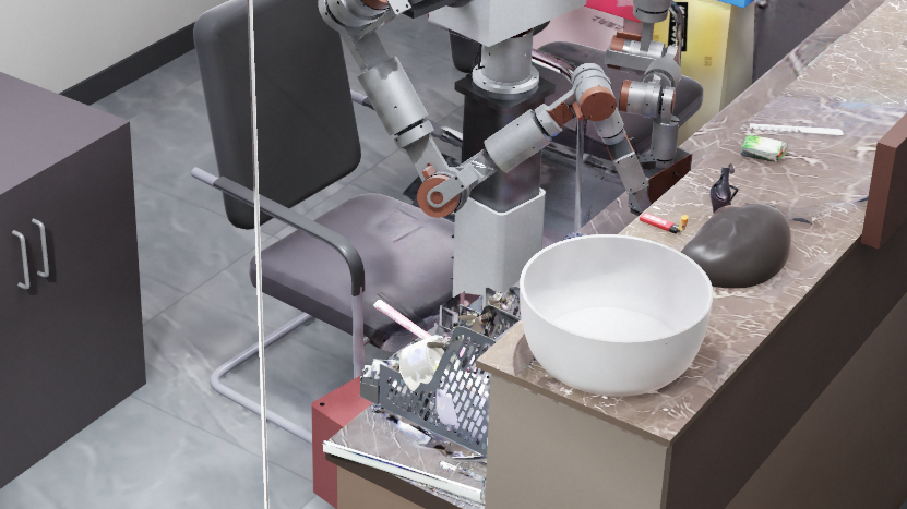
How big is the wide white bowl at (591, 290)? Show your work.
Physical size ≈ 29.9 cm
Edge pixels: (520, 315), (710, 315)
Size in pixels = 710 - 520 = 190 px
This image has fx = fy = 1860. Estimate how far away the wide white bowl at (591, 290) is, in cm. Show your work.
Distance = focal length * physical size / size in pixels = 1860 * 29.9 / 190 = 292.7 cm
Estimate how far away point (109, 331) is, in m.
4.516
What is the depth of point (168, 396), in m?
4.680
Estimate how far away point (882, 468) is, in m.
4.131
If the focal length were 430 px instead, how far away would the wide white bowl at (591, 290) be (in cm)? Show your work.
Distance = focal length * physical size / size in pixels = 430 * 29.9 / 190 = 67.7 cm
